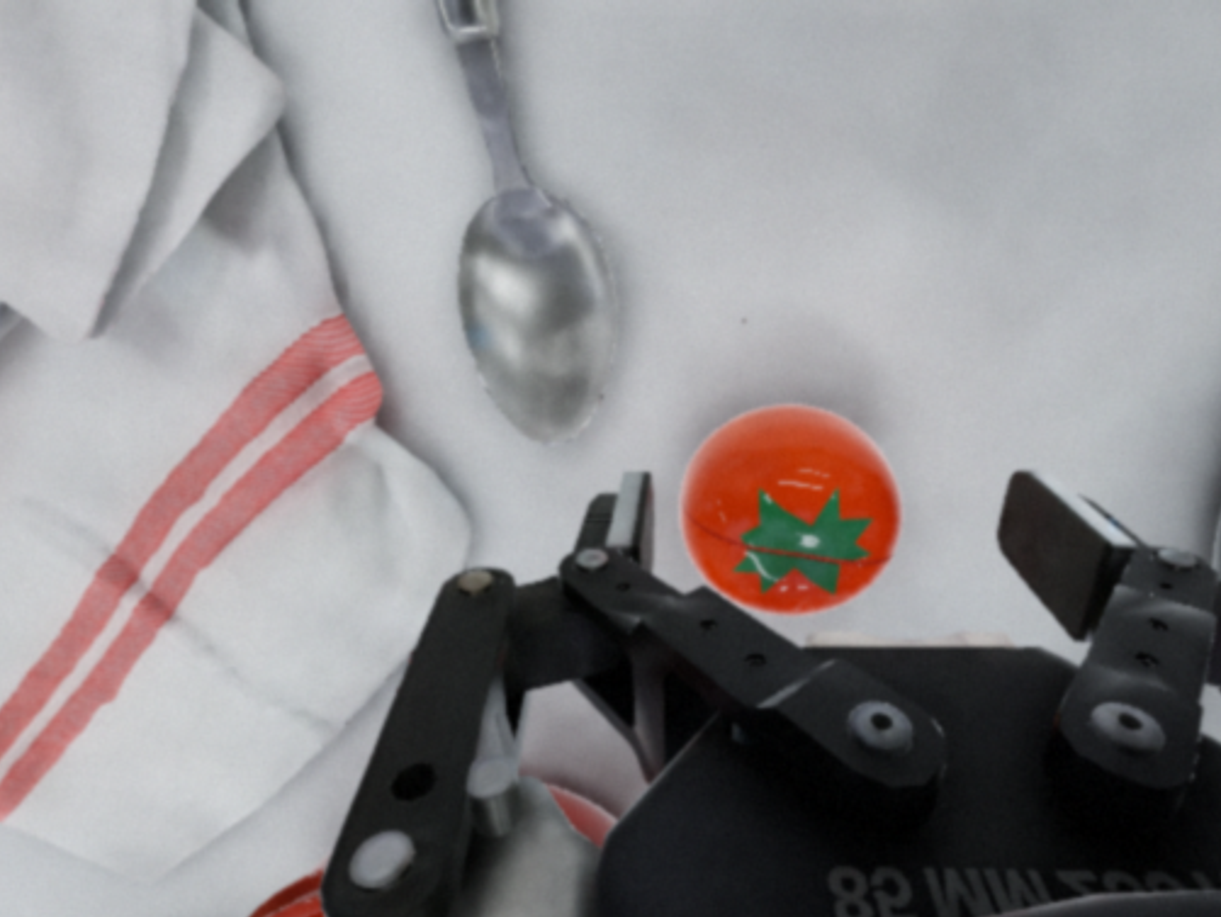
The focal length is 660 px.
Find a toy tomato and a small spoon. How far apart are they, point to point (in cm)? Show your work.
Toy tomato: pixel (791, 550), depth ≈ 16.4 cm
Small spoon: pixel (536, 266), depth ≈ 17.5 cm
Gap in the image plane ≈ 10.0 cm
Depth gap = 17.5 - 16.4 = 1.1 cm
Total distance = √(gap in the image plane² + depth gap²) = √(10.0² + 1.1²) = 10.1 cm
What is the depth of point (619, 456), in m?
0.200
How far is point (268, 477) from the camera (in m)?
0.184
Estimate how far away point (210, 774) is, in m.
0.245
